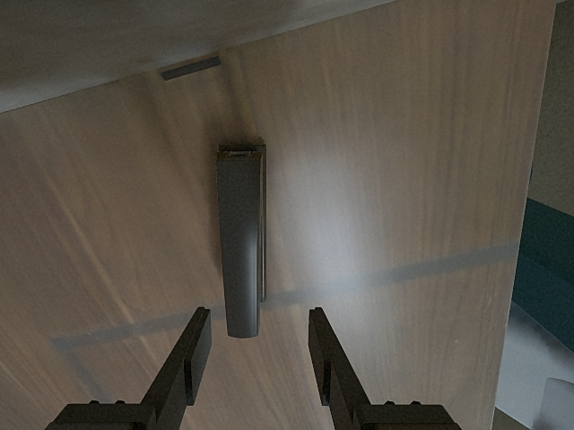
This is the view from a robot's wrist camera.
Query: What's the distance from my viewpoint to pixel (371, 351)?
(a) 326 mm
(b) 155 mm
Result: (a)
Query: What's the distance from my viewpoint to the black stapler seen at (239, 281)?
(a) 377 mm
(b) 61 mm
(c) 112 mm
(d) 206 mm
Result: (d)
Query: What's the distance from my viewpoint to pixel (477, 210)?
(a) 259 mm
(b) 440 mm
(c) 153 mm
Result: (a)
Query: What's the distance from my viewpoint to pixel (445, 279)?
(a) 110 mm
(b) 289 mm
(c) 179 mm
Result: (b)
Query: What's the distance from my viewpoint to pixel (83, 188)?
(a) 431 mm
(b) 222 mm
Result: (b)
